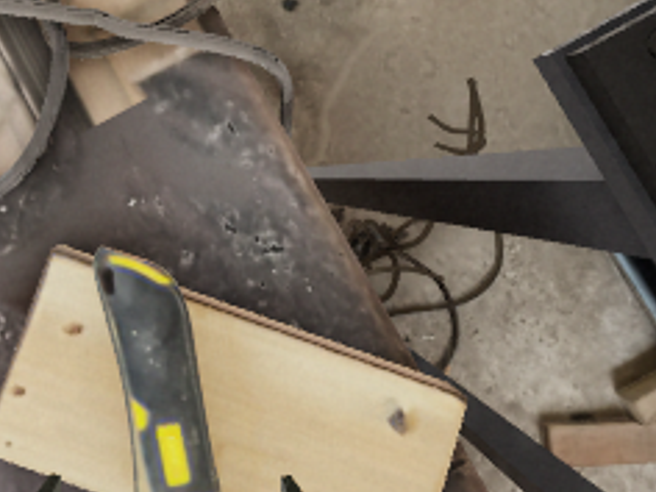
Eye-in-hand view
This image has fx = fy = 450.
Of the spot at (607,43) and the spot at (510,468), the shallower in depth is the spot at (607,43).
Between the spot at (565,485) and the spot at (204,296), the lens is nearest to the spot at (204,296).
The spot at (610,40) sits 26.3 cm from the camera.
